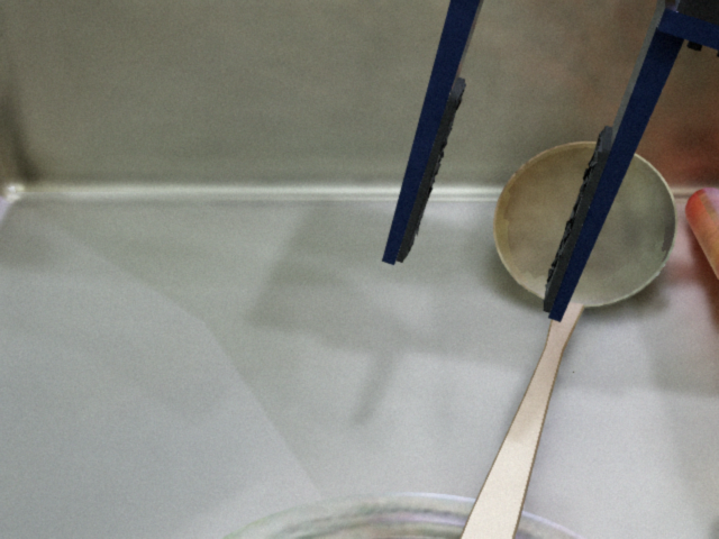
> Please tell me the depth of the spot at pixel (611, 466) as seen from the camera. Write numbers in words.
four hundred seventy-seven millimetres
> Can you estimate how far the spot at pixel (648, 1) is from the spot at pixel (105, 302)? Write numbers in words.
two hundred forty-four millimetres
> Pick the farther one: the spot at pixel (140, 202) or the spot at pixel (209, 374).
the spot at pixel (140, 202)
